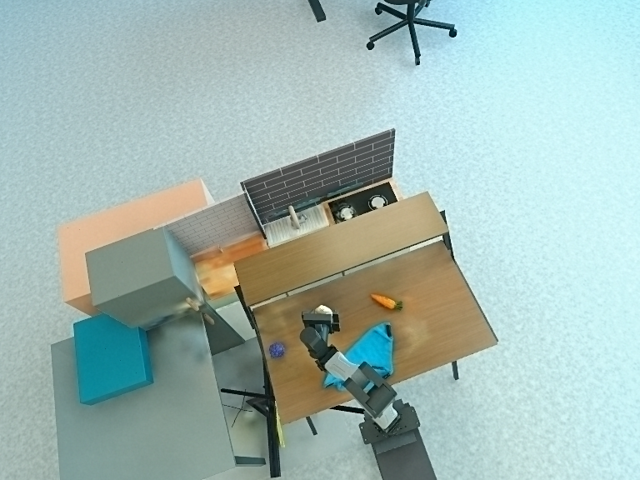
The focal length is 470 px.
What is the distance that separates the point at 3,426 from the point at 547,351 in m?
2.837

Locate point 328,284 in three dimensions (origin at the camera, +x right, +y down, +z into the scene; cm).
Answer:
(3.4, 17.4, 182.5)

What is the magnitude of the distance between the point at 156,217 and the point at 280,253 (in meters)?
0.658

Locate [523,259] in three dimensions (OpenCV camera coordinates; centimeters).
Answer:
(112.1, 10.8, 256.9)

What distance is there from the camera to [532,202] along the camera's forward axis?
8.901 ft

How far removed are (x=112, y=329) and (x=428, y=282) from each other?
4.147ft

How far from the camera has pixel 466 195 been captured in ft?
9.111

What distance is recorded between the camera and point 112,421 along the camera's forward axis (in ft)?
5.867

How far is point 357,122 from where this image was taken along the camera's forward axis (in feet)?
10.153

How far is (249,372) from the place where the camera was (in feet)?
8.040

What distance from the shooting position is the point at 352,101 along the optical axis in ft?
10.418

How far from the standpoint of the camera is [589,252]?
2.551m

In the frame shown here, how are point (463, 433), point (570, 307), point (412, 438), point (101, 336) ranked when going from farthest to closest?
point (570, 307) → point (463, 433) → point (101, 336) → point (412, 438)

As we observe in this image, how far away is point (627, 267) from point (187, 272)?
225.7 cm

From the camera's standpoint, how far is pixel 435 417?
226.8 cm

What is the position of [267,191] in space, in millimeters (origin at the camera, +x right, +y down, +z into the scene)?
(-211, -194, 1859)

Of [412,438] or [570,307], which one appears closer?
[412,438]

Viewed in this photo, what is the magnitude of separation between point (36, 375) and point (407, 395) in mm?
2001

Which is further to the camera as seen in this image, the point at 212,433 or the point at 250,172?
the point at 250,172

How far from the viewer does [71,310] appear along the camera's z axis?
2706 mm

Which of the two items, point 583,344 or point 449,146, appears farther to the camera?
point 449,146

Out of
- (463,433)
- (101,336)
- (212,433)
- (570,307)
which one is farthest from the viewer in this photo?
(570,307)

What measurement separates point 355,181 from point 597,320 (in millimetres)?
1476
